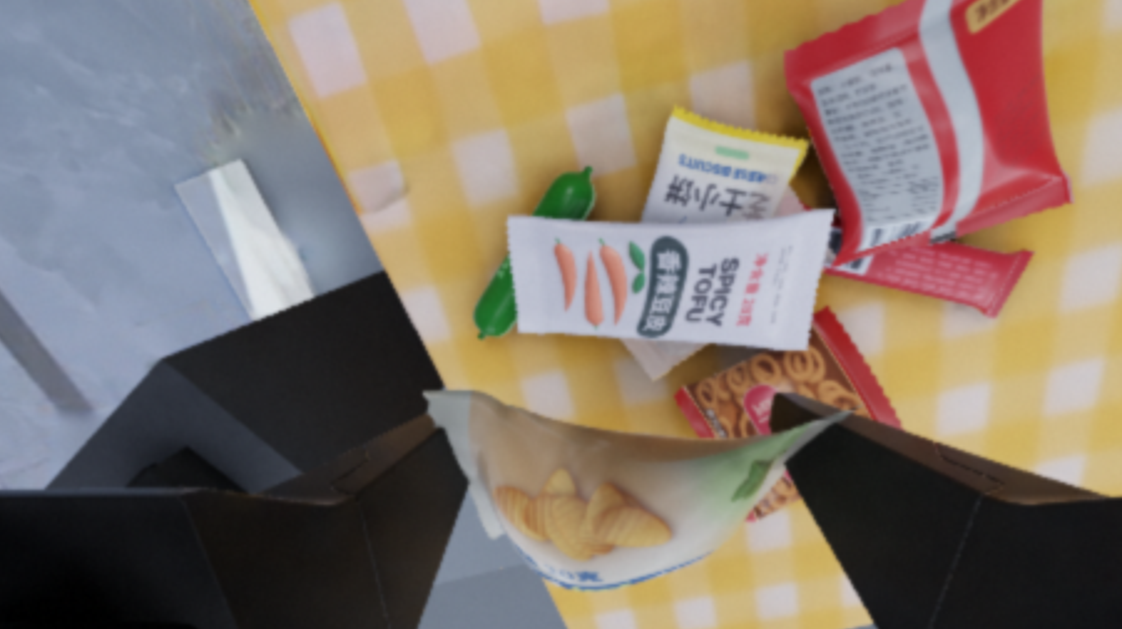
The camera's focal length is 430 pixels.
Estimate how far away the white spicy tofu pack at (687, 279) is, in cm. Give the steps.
Real span ≈ 12.9 cm
Edge pixels: (513, 279), (817, 279)
Span in the image = 817 − 513 = 304 px
Depth = focal length × real span / span in the image = 430 × 12.9 / 304 = 18.2 cm
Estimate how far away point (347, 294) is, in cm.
42.2
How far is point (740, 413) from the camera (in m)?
0.198
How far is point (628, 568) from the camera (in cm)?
10.6
